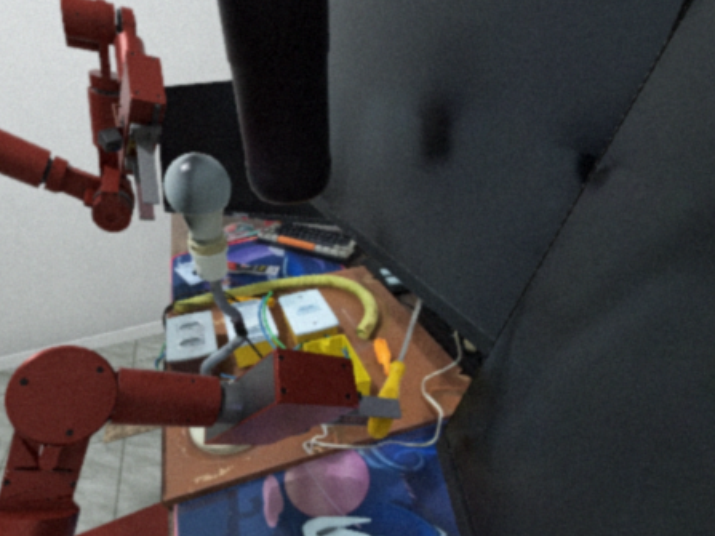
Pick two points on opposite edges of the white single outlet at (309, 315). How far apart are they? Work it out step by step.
Actual size ≈ 8.1 cm
Endpoints: (285, 322), (331, 310)
Size in the image = sqrt((331 - 285)^2 + (322 - 310)^2) = 48 px
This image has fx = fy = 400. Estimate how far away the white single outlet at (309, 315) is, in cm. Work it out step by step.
Depth = focal length * actual size / size in the image = 400 * 8.1 / 48 = 67.5 cm
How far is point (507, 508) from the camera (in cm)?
27.2
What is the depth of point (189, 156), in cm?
36.1
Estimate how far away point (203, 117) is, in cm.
101.4
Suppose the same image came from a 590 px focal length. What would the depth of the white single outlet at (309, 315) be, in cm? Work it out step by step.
Depth = focal length * actual size / size in the image = 590 * 8.1 / 48 = 99.6 cm
